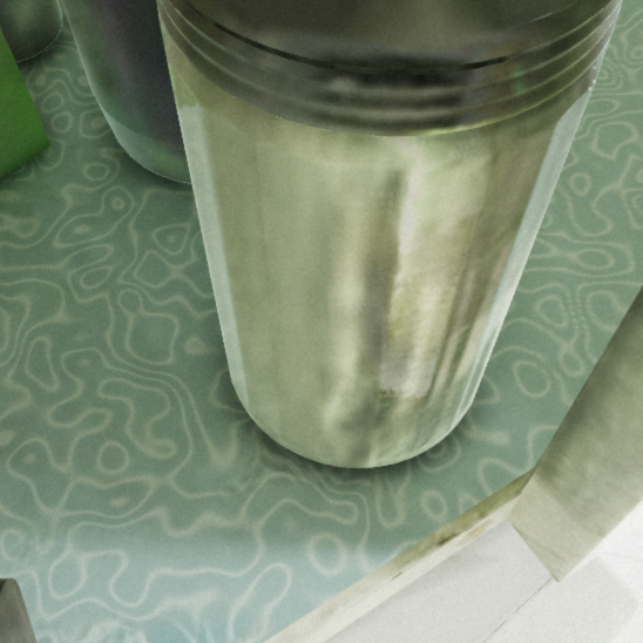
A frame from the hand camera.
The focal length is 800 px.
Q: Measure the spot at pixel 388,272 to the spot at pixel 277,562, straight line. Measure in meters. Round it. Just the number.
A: 0.09
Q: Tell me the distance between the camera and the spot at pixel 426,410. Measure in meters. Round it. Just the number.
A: 0.18
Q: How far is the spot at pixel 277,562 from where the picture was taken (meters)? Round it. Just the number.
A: 0.19
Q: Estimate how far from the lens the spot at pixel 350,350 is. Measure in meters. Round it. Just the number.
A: 0.15
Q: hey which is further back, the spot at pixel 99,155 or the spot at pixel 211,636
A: spot at pixel 99,155
